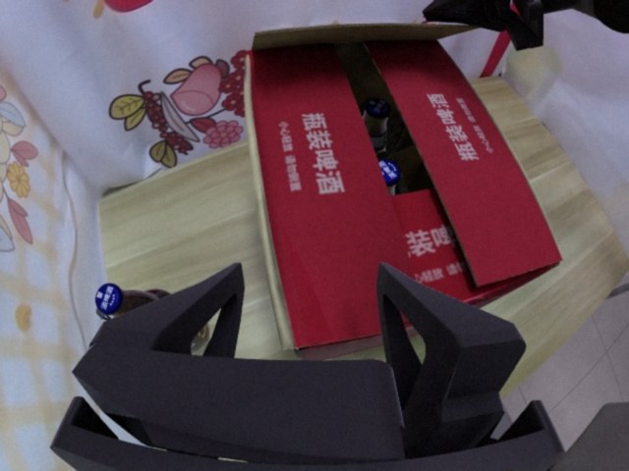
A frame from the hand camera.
Taking depth into account, pixel [480, 192] and pixel [481, 178] are 1.5 centimetres apart.
Compared with pixel [481, 178], pixel [396, 48] is farther from the lens by 6.5 centimetres.
The distance separating pixel [328, 75] and pixel [391, 127] is roughly 15.3 centimetres.
The camera is separated from the cardboard bottle crate located at [484, 226] by 21.2 centimetres.
